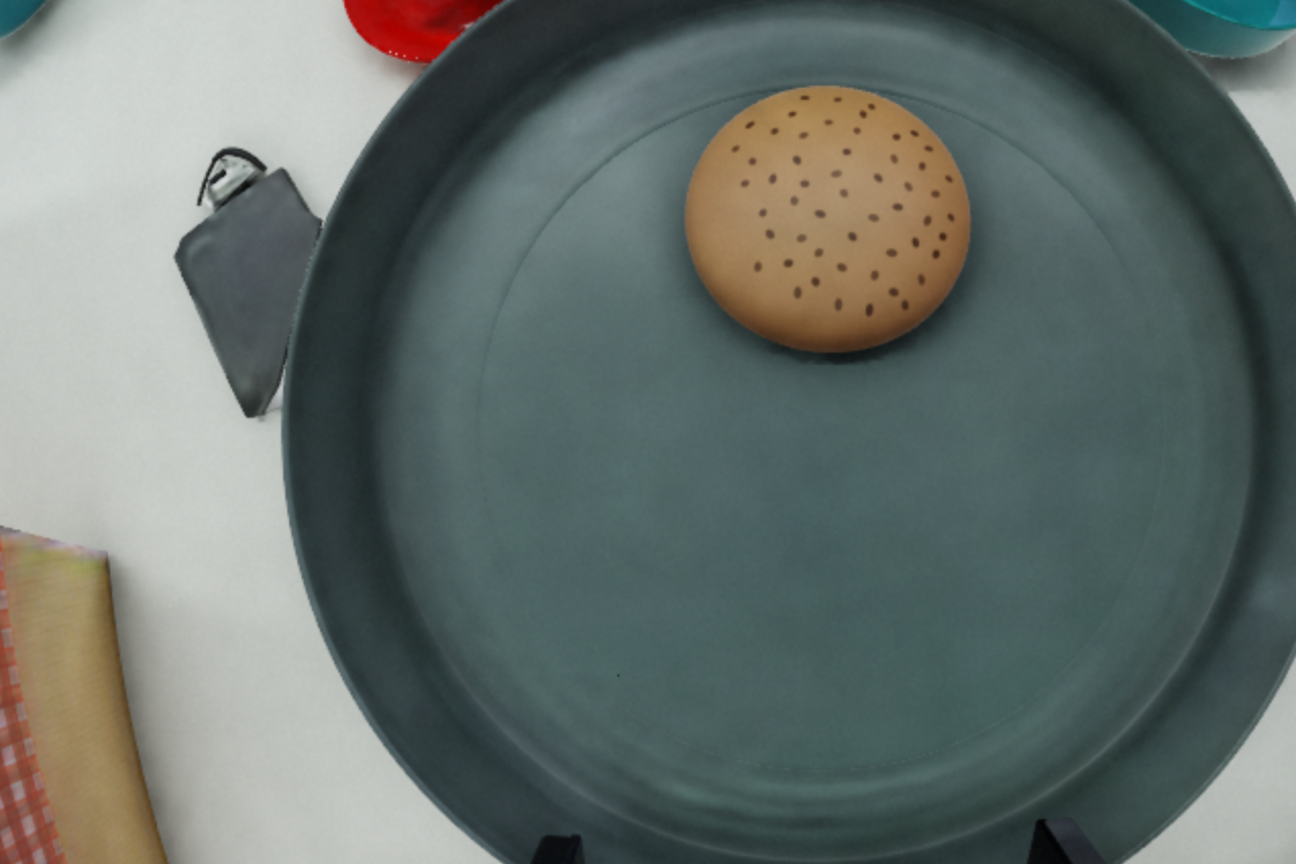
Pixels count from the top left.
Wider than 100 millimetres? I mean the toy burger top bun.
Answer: No.
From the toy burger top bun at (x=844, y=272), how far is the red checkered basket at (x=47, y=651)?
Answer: Straight line: 252 millimetres.
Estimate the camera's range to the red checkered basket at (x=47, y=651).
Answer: Somewhere near 133 millimetres.
